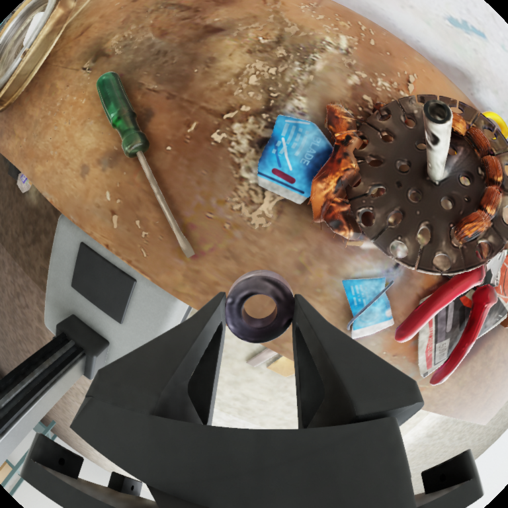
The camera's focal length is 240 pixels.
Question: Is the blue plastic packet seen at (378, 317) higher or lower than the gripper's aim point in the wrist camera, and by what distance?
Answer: down 6.5 centimetres

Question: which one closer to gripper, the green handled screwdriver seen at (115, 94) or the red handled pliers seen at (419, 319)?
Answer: the red handled pliers

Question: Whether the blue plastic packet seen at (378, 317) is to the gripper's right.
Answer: yes

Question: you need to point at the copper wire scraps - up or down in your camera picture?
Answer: up

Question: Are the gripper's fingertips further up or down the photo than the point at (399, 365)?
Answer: up

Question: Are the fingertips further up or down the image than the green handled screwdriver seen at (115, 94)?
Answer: down

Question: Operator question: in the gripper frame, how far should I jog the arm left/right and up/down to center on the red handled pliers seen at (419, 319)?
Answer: right 14.4 centimetres / down 5.6 centimetres

